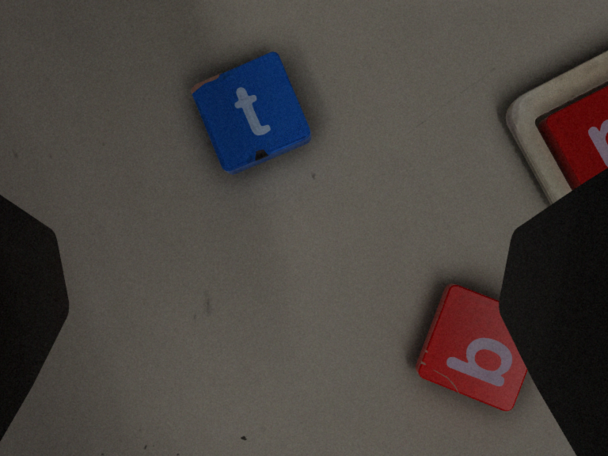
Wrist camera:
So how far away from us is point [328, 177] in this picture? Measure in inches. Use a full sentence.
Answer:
The camera is separated from point [328, 177] by 8.7 inches.
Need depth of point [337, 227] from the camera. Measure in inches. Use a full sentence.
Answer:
Looking through the camera, point [337, 227] is about 8.7 inches away.
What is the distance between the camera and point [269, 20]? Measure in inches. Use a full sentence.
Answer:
The depth at point [269, 20] is 8.9 inches.
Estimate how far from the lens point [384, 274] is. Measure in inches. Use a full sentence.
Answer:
The image puts point [384, 274] at a depth of 8.6 inches.
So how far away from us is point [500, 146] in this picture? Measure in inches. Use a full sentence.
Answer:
Looking through the camera, point [500, 146] is about 8.6 inches away.
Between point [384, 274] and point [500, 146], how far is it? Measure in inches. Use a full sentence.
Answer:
As the crow flies, point [500, 146] to point [384, 274] is 2.3 inches.
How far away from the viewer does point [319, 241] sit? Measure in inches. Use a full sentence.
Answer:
The distance from the camera to point [319, 241] is 8.7 inches.
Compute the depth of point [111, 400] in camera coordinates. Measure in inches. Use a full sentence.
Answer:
In this image, the depth of point [111, 400] is roughly 8.7 inches.
